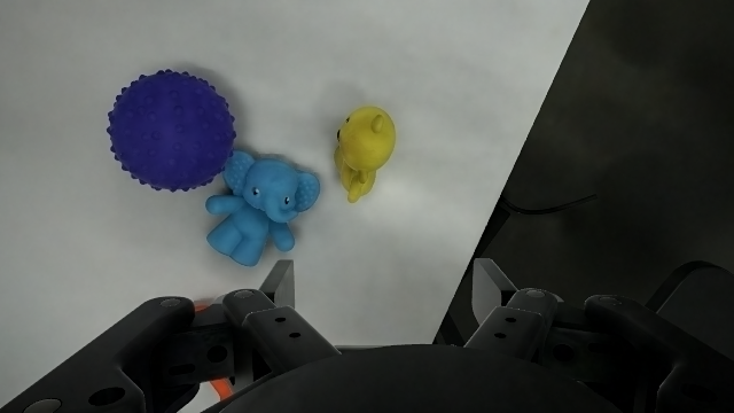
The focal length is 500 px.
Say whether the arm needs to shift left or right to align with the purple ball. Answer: Left for the purple ball.
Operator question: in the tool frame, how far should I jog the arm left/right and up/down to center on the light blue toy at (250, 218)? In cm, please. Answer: To line the gripper up with the light blue toy at (250, 218) in its own frame, it should move 9.7 cm left and 1.7 cm down.
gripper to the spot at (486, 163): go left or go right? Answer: Right, that's it.
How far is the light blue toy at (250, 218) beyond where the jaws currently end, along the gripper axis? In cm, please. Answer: 19.4 cm.
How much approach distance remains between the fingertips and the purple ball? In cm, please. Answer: About 13.6 cm, forward only.
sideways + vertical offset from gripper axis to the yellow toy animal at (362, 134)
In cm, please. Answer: Move 0.9 cm left and 4.9 cm up to align with the yellow toy animal at (362, 134).
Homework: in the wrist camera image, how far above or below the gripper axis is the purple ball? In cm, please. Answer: Jog 4.5 cm up.
